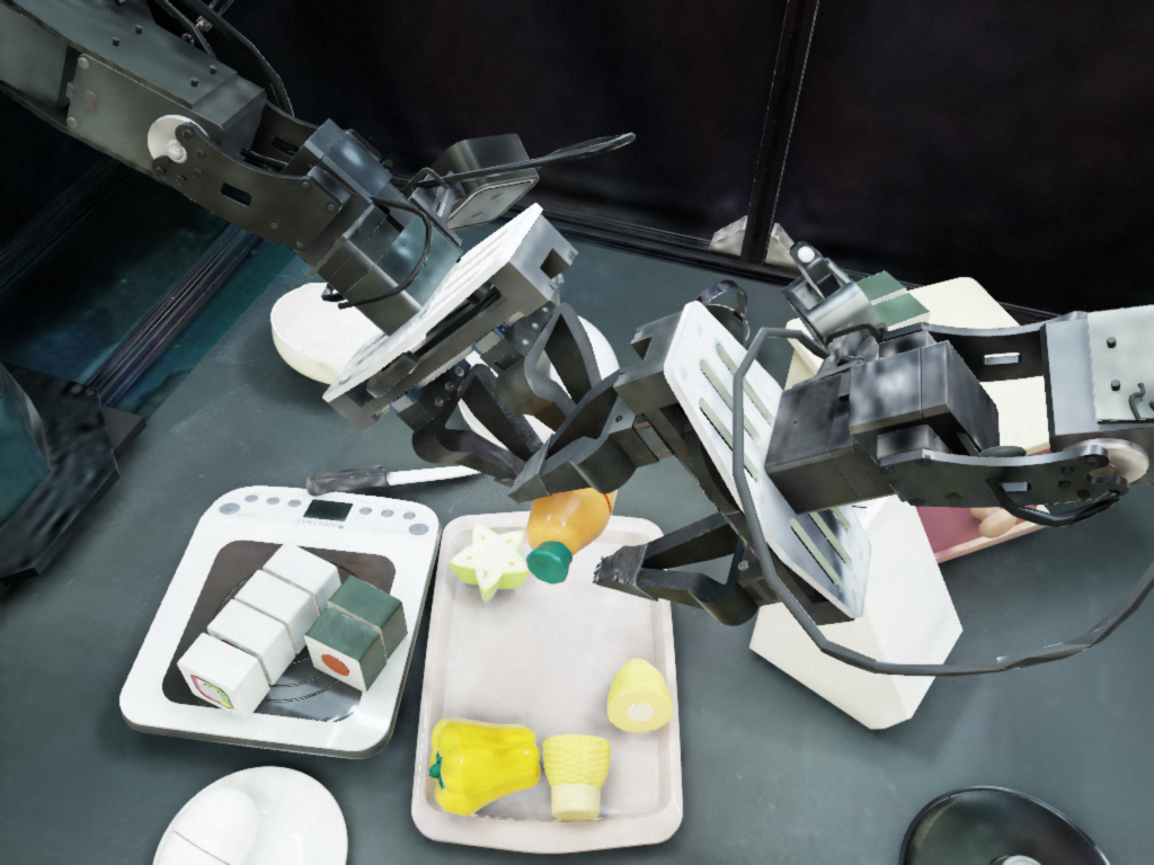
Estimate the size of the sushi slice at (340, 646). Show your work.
Real size: about 4.8 cm
Edge pixels: (308, 630), (383, 667)
Size in the image = sqrt((383 - 308)^2 + (667 - 630)^2) = 84 px
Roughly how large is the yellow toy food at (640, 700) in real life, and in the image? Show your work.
Real size: about 4.1 cm
Edge pixels: (640, 659), (640, 731)
Size in the image = 731 - 659 = 72 px
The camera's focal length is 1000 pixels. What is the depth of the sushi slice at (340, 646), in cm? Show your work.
Distance = focal length * real size / size in the image = 1000 * 4.8 / 84 = 57.1 cm
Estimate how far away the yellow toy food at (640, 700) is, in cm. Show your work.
Distance = focal length * real size / size in the image = 1000 * 4.1 / 72 = 56.9 cm
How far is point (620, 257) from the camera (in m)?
0.89
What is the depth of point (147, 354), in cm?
78.5
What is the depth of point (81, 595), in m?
0.64
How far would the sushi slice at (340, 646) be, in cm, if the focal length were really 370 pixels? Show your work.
Distance = focal length * real size / size in the image = 370 * 4.8 / 84 = 21.1 cm
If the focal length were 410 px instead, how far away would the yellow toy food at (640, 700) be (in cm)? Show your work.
Distance = focal length * real size / size in the image = 410 * 4.1 / 72 = 23.3 cm
